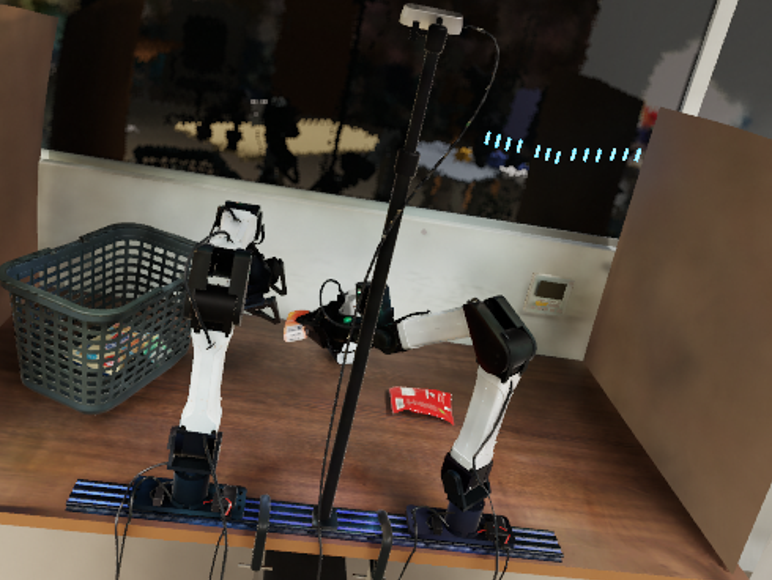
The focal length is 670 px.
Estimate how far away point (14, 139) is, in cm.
156.4
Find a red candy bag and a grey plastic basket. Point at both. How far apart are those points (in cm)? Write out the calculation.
Red candy bag: at (424, 402), depth ≈ 162.7 cm
Grey plastic basket: at (82, 397), depth ≈ 134.0 cm
Difference in the image plane ≈ 71.9 cm
Depth difference = 162.7 − 134.0 = 28.7 cm
Straight-line distance = √(difference in the image plane² + depth difference²) = √(71.9² + 28.7²) = 77.4 cm
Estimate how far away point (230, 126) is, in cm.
177.3
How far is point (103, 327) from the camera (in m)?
1.271
